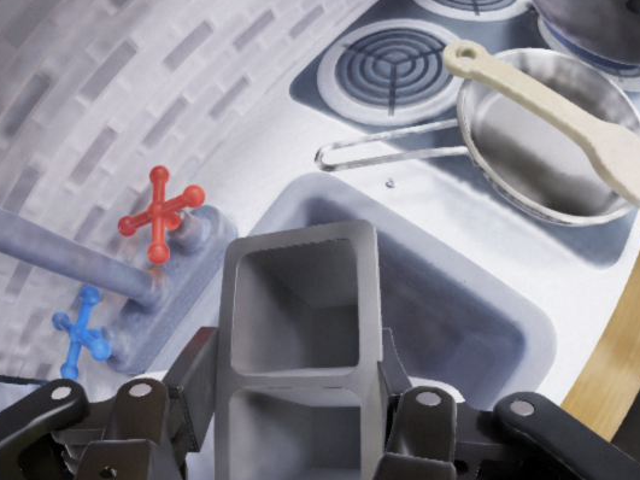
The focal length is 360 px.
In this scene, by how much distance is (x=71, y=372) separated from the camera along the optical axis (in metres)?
0.165

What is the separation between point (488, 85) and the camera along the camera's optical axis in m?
0.180

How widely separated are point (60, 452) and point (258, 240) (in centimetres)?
8.7

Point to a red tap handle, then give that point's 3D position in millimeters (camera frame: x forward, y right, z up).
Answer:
(157, 252), at (167, -81, -6)

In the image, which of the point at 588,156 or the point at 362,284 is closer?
the point at 362,284

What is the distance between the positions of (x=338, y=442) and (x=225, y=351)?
6.5 cm

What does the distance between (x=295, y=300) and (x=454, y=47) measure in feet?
0.567

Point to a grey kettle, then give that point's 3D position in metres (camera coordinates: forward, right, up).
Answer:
(636, 18), at (0.137, 0.201, 0.147)

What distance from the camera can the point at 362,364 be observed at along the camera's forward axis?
9.0 centimetres

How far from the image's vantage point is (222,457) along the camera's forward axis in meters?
0.091

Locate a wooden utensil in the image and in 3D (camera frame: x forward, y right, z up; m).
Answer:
(629, 163), at (0.135, 0.158, 0.042)

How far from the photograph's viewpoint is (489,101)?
0.206 meters

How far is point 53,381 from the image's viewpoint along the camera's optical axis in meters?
0.064

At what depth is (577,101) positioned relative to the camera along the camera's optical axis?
18.8 centimetres

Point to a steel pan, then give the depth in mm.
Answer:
(495, 141), 196 mm

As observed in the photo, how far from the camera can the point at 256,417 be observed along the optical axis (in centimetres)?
10.6

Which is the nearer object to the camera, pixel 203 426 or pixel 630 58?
pixel 203 426

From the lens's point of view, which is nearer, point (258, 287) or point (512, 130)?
point (258, 287)

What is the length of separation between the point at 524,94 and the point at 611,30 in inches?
3.93

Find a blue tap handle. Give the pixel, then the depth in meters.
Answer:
(95,340), 0.164 meters

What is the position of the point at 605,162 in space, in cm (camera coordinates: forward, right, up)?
(13.9, 14.2, 4.1)

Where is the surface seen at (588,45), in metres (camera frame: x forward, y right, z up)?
(0.176, 0.183, 0.138)
